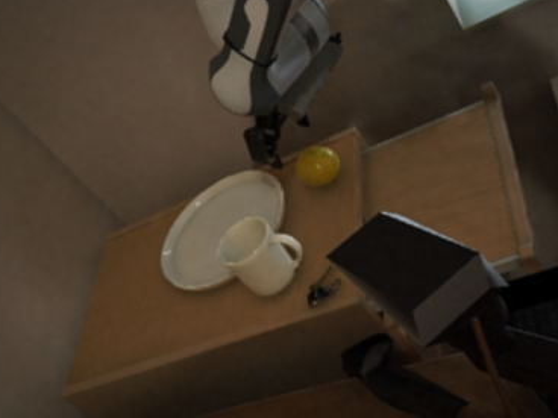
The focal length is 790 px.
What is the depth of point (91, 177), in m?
1.683
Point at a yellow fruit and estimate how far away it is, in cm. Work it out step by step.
Location: (313, 162)
Opposite edges: (295, 166), (339, 166)
Size in pixels = 339 − 295 = 44 px
Actual size ≈ 7.2 cm
Distance from the camera = focal length × actual size / size in pixels = 790 × 7.2 / 44 = 129.3 cm
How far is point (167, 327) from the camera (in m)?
1.320
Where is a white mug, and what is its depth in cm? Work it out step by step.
Location: (252, 264)
Opposite edges: (227, 230), (291, 278)
Size in pixels = √((291 − 227)² + (278 − 230)²) = 80 px
Actual size ≈ 12.5 cm
Distance from the camera = focal length × actual size / size in pixels = 790 × 12.5 / 80 = 123.4 cm
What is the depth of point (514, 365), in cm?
42.7
